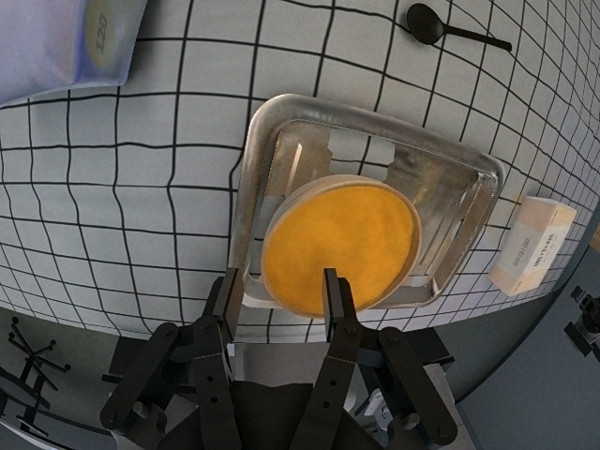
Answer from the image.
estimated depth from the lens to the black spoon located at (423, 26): 14.9 centimeters.
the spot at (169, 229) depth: 20.3 centimeters.
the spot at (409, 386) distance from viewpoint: 8.3 centimeters.
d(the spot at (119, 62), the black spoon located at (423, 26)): 21.0 centimeters.
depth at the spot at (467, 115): 19.4 centimeters.
